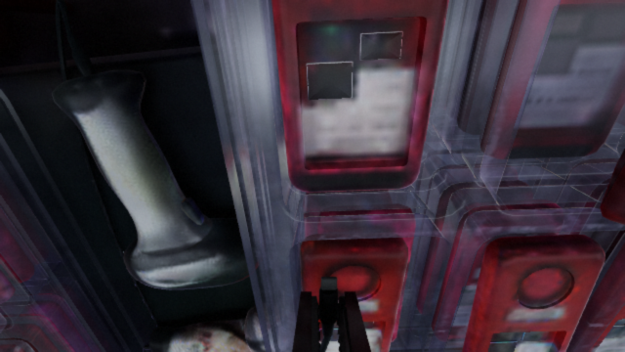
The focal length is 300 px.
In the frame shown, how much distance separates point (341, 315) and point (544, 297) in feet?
0.35

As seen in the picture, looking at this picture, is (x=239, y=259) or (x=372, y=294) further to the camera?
(x=239, y=259)

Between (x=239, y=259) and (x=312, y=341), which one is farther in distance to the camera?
(x=239, y=259)

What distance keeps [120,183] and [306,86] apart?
0.14m

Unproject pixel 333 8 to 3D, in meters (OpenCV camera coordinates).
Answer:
(0.006, -0.047, 0.085)

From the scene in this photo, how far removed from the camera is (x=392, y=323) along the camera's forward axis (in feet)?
0.53

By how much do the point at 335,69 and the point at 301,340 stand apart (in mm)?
89

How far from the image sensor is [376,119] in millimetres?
106

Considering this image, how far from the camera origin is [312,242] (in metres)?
0.14

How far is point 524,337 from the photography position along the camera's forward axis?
162 millimetres

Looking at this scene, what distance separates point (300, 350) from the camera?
0.10 meters

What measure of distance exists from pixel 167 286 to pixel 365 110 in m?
0.17

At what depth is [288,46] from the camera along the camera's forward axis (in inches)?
3.53

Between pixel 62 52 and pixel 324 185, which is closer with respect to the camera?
pixel 324 185

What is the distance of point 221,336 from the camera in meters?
0.27

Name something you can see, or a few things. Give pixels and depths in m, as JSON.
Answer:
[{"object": "filled tray", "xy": [51, 241], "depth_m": 0.212}, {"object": "scanner", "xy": [99, 105], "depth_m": 0.159}]

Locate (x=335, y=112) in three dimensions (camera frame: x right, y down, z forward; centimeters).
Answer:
(0.8, -2.2, 10.5)

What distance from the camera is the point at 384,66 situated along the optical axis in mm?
97
